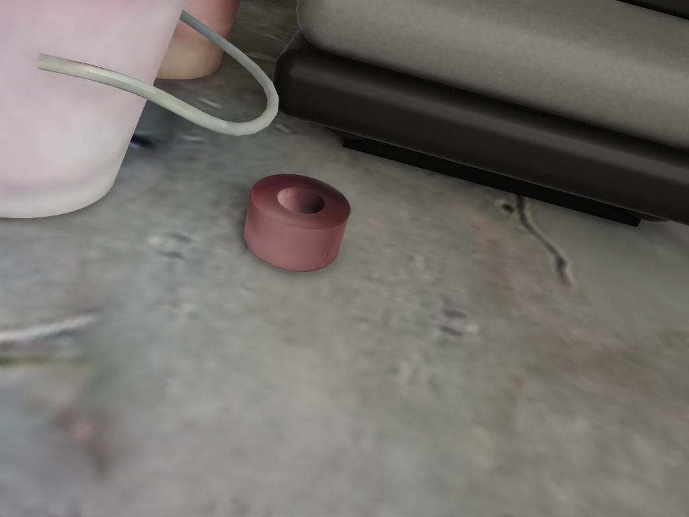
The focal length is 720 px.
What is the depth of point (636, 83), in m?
0.633
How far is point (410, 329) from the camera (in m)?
0.567
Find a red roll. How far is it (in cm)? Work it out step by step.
Pixel: (280, 223)
Endpoints: (247, 213), (344, 232)
Apparent span = √((344 − 247)² + (232 − 213)²) = 99 px
Physical span ≈ 8.1 cm
Distance from the camera = focal length × physical span ÷ apparent span = 720 × 8.1 ÷ 99 = 58.9 cm
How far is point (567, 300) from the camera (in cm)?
64.9
